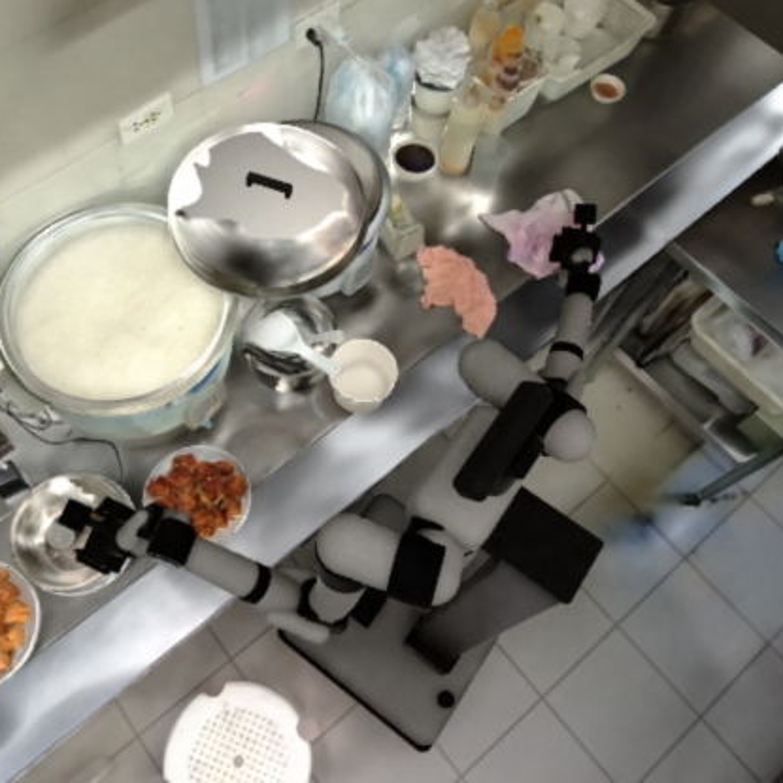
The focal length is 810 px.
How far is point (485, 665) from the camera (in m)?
2.250
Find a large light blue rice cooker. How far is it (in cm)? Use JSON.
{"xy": [159, 414], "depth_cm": 153.0}
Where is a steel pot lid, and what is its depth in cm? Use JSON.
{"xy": [312, 227], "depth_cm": 155.7}
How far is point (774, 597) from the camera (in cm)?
235.3
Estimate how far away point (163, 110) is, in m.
1.578
